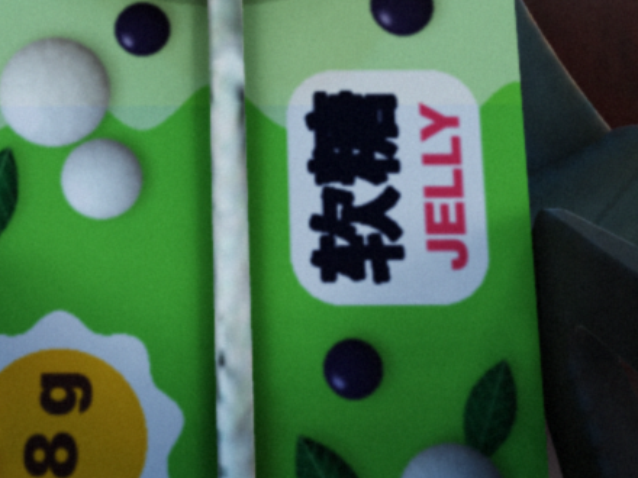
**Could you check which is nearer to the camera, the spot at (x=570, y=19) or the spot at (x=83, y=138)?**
spot at (x=83, y=138)

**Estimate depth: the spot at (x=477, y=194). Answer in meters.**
0.121

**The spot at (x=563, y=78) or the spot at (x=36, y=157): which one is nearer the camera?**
spot at (x=36, y=157)

